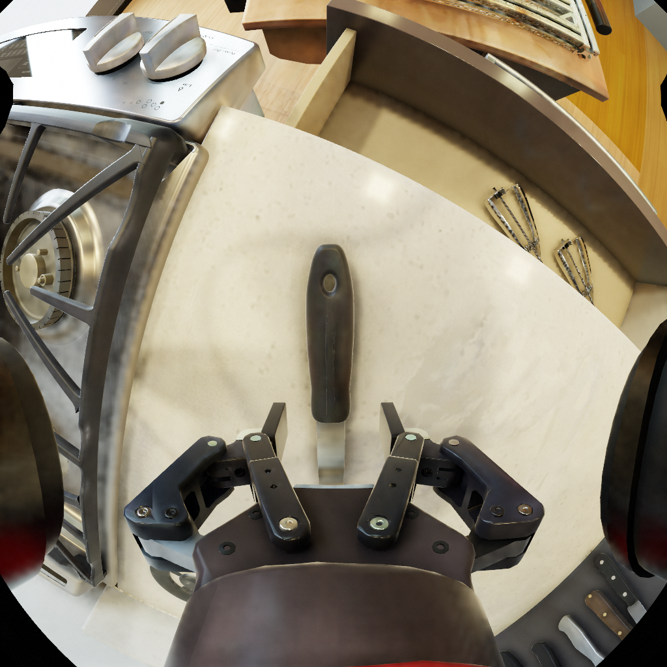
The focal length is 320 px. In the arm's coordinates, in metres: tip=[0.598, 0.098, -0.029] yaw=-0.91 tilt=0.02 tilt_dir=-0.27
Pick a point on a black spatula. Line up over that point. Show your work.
Black spatula: pixel (333, 383)
Spot straight below the gripper: (332, 394)
Error right in the picture ≈ 0.000 m
Error up in the picture ≈ 0.009 m
Picture right, in the arm's axes = (cos(yaw), sin(yaw)) = (cos(-0.91), sin(-0.91)) = (0.614, -0.790)
Picture up, in the arm's axes = (-sin(yaw), cos(yaw)) = (0.790, 0.614)
Move = error right × picture right + error up × picture up = 0.000 × (0.614, -0.790) + 0.009 × (0.790, 0.614) = (0.007, 0.006) m
Goal = tip + move = (0.598, 0.098) + (0.007, 0.006) = (0.605, 0.104) m
Distance to move = √(0.007² + 0.006²) = 0.009 m
Lined up before the move (within 0.02 m)? 0.009 < 0.02, so yes
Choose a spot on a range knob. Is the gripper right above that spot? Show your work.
Range knob: pixel (184, 36)
Spot straight below the gripper: (332, 394)
Error right in the picture ≈ -0.105 m
Error up in the picture ≈ 0.262 m
Picture right, in the arm's axes = (cos(yaw), sin(yaw)) = (cos(-0.91), sin(-0.91)) = (0.614, -0.790)
Picture up, in the arm's axes = (-sin(yaw), cos(yaw)) = (0.790, 0.614)
Move = error right × picture right + error up × picture up = -0.105 × (0.614, -0.790) + 0.262 × (0.790, 0.614) = (0.143, 0.244) m
Goal = tip + move = (0.598, 0.098) + (0.143, 0.244) = (0.741, 0.342) m
Distance to move = √(0.143² + 0.244²) = 0.283 m
Lined up (within 0.02 m)? 0.283 ≥ 0.02, so no
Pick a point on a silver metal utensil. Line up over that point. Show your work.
Silver metal utensil: pixel (557, 254)
Spot straight below the gripper: (332, 394)
Error right in the picture ≈ 0.331 m
Error up in the picture ≈ 0.118 m
Picture right, in the arm's axes = (cos(yaw), sin(yaw)) = (cos(-0.91), sin(-0.91)) = (0.614, -0.790)
Picture up, in the arm's axes = (-sin(yaw), cos(yaw)) = (0.790, 0.614)
Move = error right × picture right + error up × picture up = 0.331 × (0.614, -0.790) + 0.118 × (0.790, 0.614) = (0.296, -0.189) m
Goal = tip + move = (0.598, 0.098) + (0.296, -0.189) = (0.894, -0.091) m
Distance to move = √(0.296² + (-0.189)²) = 0.351 m
Lined up before the move (within 0.02 m)? 0.351 ≥ 0.02, so no
